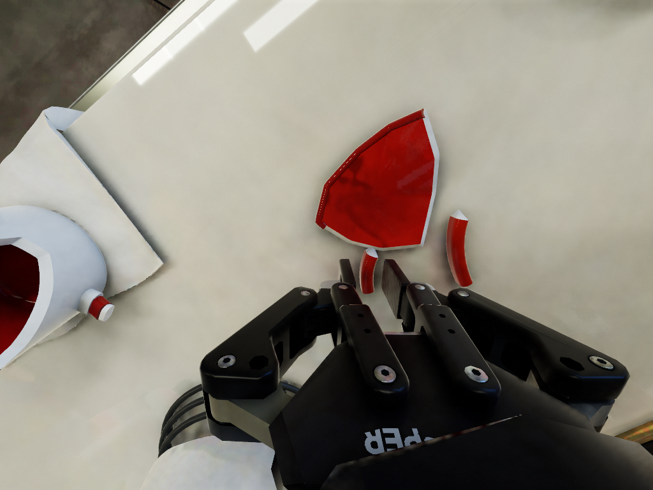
For my lab report, what is the width of the large red mug shard located at column 396, row 188? Answer in a sentence.

Edge to edge, the large red mug shard located at column 396, row 188 spans 62 millimeters.

camera to the large red mug shard located at column 396, row 188 distance pls
Answer in a sentence.

From the viewpoint of this photo, the large red mug shard located at column 396, row 188 is 167 millimeters away.

